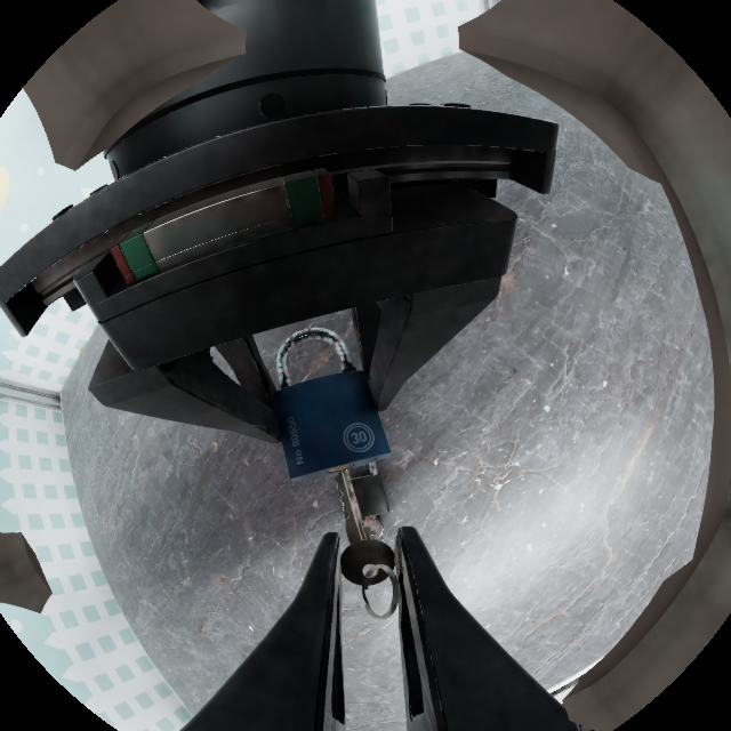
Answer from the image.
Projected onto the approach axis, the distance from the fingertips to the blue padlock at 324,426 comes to 0.028 meters.
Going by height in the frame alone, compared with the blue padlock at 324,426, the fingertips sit lower.
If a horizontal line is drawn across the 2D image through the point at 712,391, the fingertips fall below it.
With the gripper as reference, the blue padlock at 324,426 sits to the left.
